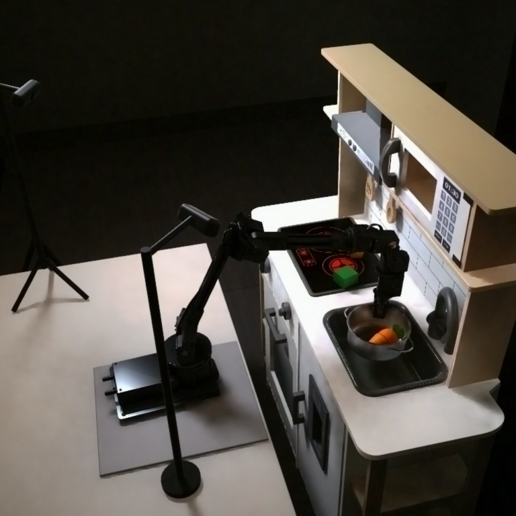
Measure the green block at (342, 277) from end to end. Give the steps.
Physical span ~ 5.3 cm
Endpoints: (334, 281), (356, 272)
Apparent span = sqrt((356 - 334)**2 + (281 - 272)**2) = 24 px
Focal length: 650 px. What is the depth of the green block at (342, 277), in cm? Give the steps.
Distance from the camera = focal length * physical span / apparent span = 650 * 5.3 / 24 = 143.5 cm
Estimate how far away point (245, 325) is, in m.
2.140
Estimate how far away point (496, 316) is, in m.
1.067
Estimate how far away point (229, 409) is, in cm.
127.6
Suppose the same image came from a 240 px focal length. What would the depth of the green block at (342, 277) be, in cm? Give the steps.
Distance from the camera = focal length * physical span / apparent span = 240 * 5.3 / 24 = 53.0 cm
